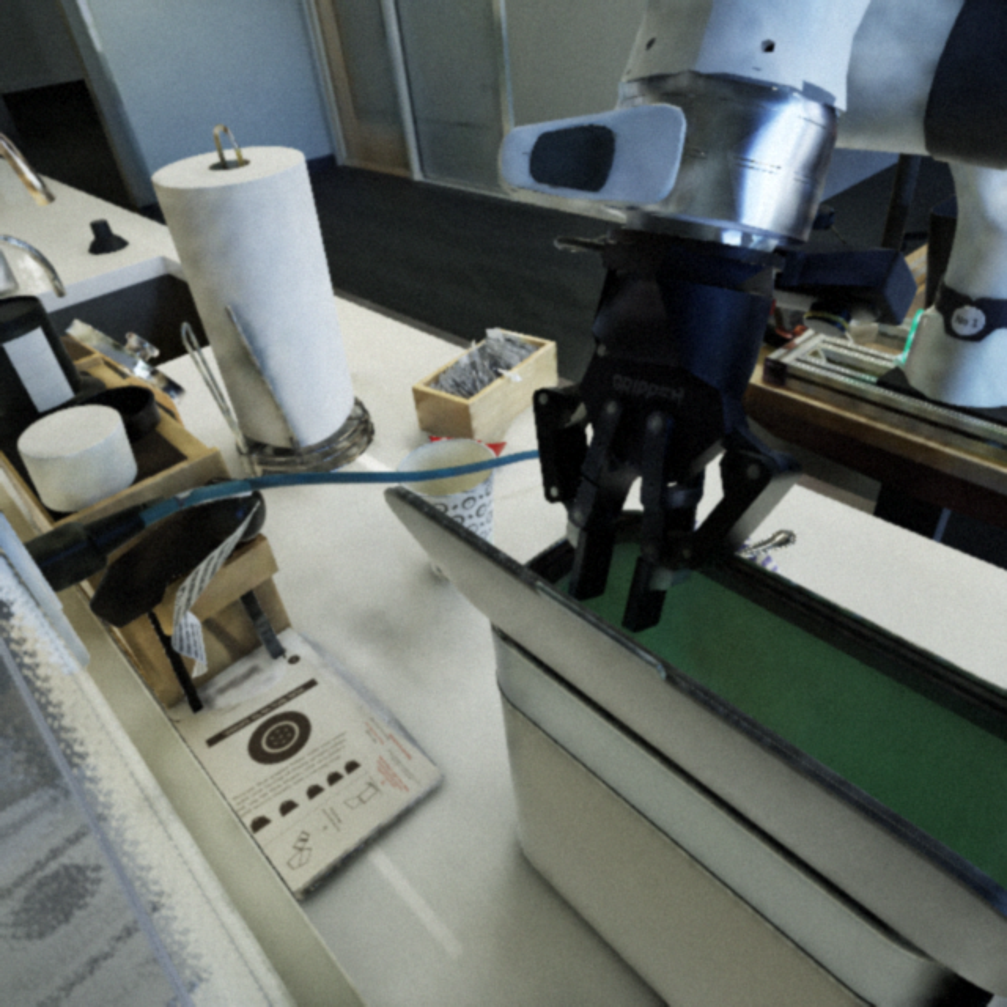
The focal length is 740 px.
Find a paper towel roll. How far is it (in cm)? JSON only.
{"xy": [276, 298], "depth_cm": 72.6}
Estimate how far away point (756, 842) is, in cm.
26.1
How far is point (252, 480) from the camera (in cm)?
43.5
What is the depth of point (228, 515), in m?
0.51
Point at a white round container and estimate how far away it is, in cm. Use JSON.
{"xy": [60, 452], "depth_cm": 46.9}
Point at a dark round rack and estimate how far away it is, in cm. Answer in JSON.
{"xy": [247, 447], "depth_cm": 83.9}
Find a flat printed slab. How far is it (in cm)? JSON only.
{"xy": [306, 757], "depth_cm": 53.9}
